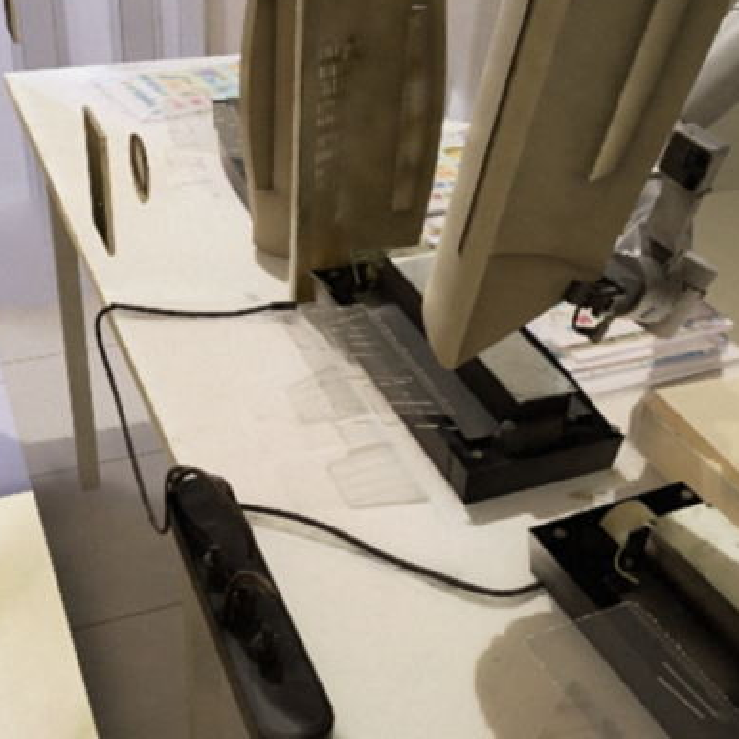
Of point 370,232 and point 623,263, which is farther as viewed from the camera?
point 370,232

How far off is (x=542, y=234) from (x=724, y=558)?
0.27 metres

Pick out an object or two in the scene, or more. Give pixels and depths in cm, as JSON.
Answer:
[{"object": "beige cover", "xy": [554, 194], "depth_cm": 76.6}]

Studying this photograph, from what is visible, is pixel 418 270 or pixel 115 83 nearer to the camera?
pixel 418 270

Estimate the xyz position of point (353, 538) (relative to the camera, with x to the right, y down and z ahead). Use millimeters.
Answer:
(-14, 143, 880)

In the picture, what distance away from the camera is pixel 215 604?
0.77m

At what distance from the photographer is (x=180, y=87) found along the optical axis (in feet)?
5.79

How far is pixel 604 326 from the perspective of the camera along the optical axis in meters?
0.94

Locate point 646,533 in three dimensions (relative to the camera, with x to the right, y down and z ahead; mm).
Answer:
(217, 129, 832)

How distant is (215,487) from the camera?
30.51 inches

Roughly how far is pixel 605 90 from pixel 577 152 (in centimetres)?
5.0

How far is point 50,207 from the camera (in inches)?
72.93

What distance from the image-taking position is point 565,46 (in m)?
0.68

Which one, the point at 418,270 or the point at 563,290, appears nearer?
the point at 563,290

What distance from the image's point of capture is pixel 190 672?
1.35 m

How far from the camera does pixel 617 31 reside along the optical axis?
67.2 centimetres

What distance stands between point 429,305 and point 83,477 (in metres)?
1.64

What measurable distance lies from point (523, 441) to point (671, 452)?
0.15m
